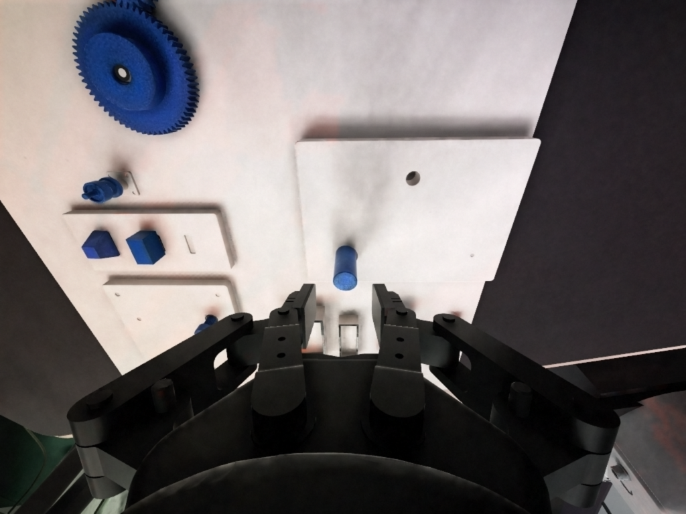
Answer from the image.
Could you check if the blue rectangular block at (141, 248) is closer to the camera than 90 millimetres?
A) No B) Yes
A
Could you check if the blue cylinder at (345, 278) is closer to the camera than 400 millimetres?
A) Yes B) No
A
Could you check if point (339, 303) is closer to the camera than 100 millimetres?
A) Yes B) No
B
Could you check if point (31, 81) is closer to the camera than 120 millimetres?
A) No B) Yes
A
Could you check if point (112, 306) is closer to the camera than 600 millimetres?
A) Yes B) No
A
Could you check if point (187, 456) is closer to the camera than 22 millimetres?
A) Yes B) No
B
